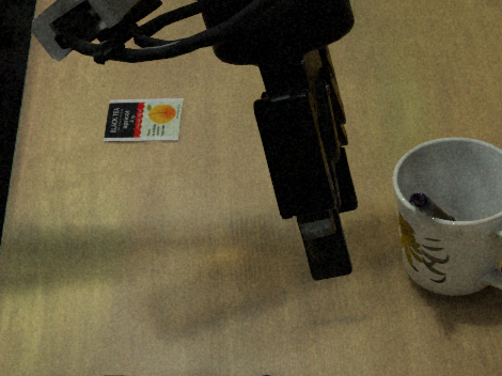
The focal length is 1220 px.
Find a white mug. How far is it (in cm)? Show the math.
Pixel: (486, 193)
Opposite edges: (455, 138), (476, 291)
Size in the image = √((476 − 455)² + (291 − 138)²) = 154 px
Real size ≈ 11.6 cm
Depth = focal length × real size / size in the image = 1220 × 11.6 / 154 = 91.9 cm
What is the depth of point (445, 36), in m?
1.154
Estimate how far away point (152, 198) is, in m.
0.994
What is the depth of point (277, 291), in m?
0.928
